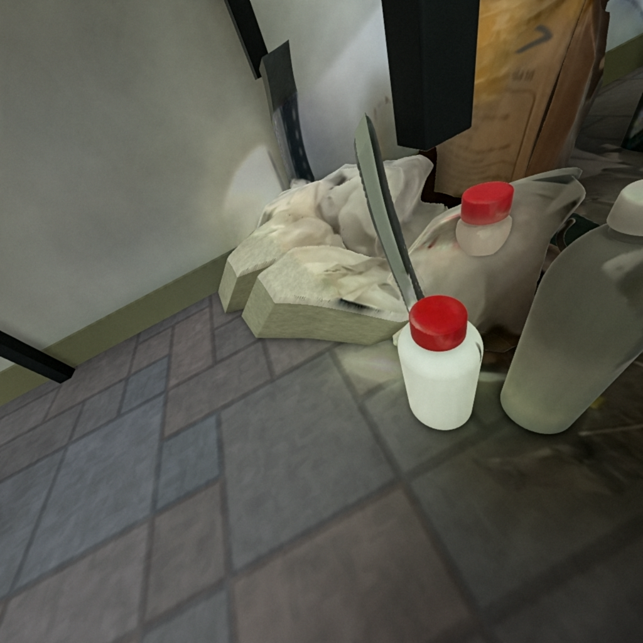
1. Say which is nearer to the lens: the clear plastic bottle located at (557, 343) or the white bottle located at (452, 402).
The clear plastic bottle
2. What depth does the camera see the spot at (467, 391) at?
Approximately 242 millimetres
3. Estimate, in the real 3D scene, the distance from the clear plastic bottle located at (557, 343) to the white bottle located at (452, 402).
Approximately 102 millimetres
